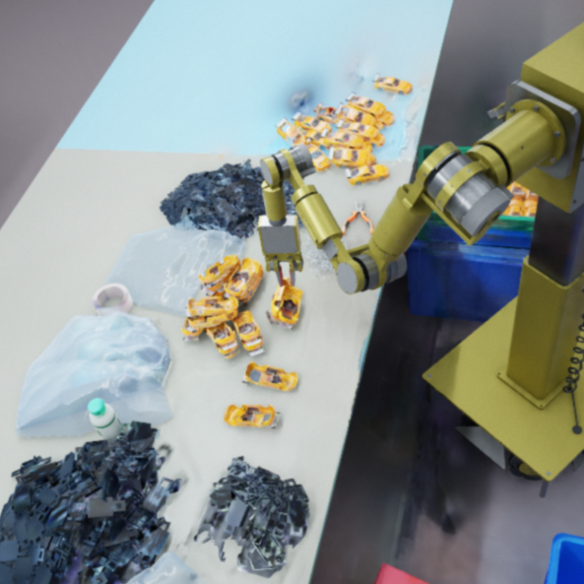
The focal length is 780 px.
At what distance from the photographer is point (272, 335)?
6.759 ft

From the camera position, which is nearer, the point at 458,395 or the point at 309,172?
the point at 309,172

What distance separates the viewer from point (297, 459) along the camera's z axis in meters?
1.812

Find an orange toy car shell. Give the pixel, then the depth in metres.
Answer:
(287, 307), 2.102 metres

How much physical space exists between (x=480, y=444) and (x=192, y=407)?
95.0 cm

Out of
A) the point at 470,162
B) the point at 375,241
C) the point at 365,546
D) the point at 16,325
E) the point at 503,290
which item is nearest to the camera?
the point at 470,162

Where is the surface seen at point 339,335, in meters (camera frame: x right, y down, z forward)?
(0.124, 0.114, 2.032)

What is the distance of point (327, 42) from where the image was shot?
9.576 feet

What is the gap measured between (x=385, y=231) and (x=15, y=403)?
1.094 meters

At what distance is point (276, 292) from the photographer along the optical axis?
6.840 ft

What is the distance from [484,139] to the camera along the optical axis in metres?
1.433

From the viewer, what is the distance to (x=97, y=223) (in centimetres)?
243.2

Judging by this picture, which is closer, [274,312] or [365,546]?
[274,312]

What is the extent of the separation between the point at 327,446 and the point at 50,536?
25.09 inches

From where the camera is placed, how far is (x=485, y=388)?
7.677 ft

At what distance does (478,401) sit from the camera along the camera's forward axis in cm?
231.4

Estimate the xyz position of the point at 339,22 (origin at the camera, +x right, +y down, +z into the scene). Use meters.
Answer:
(0.182, -1.033, 3.000)

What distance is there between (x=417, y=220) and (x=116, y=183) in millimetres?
1333
